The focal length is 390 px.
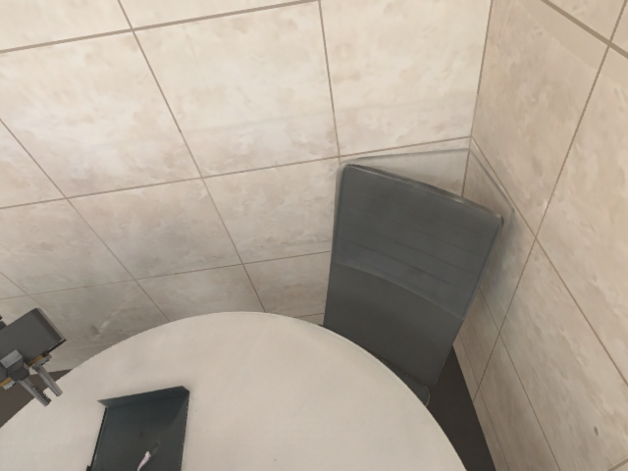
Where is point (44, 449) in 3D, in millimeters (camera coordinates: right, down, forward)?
(-530, 423, 805)

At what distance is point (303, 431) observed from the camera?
0.742 m

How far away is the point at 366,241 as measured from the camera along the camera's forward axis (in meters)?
1.058

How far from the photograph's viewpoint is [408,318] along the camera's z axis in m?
1.039

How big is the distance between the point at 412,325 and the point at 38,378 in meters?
1.713

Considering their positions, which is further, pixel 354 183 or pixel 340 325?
pixel 340 325

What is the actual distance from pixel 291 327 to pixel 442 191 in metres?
0.466

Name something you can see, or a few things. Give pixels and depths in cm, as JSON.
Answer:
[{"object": "grey chair", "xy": [431, 258], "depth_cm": 95.1}]

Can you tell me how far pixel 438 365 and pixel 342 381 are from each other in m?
0.345

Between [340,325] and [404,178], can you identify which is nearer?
[404,178]

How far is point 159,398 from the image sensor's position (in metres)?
0.835

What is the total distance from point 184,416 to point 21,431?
1.144 ft

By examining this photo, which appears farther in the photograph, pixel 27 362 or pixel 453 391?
pixel 453 391

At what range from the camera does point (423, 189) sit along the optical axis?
0.920 meters

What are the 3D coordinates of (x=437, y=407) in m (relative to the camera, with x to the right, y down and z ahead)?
(0.456, 0.635, 1.428)

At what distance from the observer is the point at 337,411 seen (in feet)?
2.478

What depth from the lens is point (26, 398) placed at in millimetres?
1748

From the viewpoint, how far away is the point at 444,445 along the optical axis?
2.240 feet
